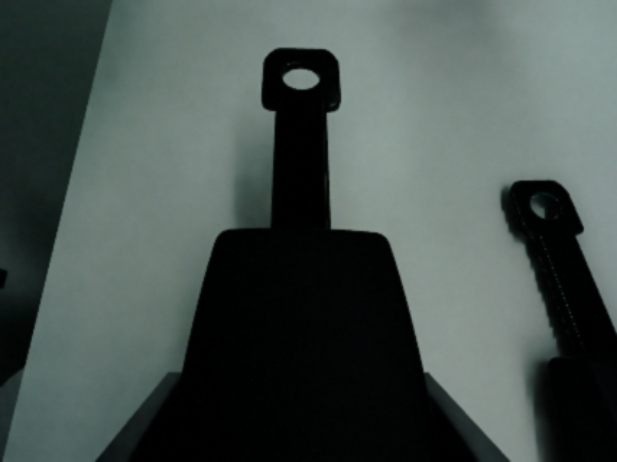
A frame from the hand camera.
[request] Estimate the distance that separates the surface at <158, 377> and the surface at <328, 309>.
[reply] approximately 10.6 centimeters
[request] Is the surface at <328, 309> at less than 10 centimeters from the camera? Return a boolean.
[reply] true
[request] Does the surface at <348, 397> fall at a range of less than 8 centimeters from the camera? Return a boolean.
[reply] true
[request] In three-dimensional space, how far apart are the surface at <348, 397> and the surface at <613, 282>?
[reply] approximately 17.1 centimeters
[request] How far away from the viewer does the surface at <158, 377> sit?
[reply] approximately 13.6 centimeters
